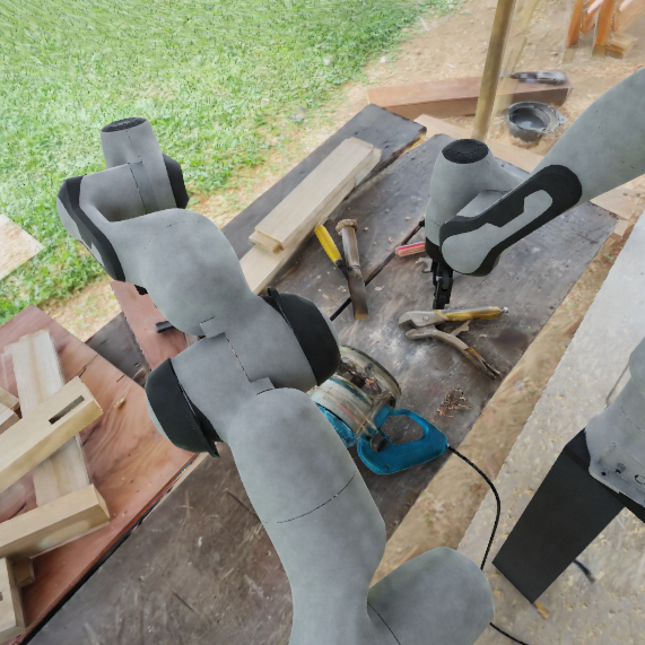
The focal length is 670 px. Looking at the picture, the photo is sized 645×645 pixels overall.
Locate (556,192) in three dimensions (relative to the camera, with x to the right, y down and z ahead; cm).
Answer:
(29.3, -16.3, 84.2)

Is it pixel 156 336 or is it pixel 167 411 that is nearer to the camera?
pixel 167 411

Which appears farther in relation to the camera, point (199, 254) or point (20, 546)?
point (20, 546)

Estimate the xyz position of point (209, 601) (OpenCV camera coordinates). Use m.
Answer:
(-0.181, 0.446, 1.070)

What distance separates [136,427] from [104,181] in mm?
490

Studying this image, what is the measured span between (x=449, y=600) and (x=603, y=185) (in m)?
0.524

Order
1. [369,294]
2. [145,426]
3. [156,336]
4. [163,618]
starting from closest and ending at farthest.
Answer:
[163,618]
[145,426]
[156,336]
[369,294]

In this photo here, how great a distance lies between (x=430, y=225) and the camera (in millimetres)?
1122

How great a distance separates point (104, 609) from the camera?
106.6 cm

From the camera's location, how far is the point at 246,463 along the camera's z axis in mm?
632

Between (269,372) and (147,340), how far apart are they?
70.0 cm

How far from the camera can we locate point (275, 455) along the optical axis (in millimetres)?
619

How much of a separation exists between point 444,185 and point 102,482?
765mm

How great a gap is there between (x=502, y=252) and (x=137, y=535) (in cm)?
75.5

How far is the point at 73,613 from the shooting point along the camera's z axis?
1062 millimetres

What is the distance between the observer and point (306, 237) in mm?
1516

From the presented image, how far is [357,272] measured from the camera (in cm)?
143.3

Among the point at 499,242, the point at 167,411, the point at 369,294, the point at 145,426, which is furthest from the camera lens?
the point at 369,294

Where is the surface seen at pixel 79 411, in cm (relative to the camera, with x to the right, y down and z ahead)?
(-41.0, 15.1, 113.6)

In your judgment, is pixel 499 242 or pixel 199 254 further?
pixel 499 242

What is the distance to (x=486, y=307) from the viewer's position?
138.0cm

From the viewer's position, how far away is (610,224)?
1.552 meters

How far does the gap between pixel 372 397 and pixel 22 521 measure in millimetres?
629
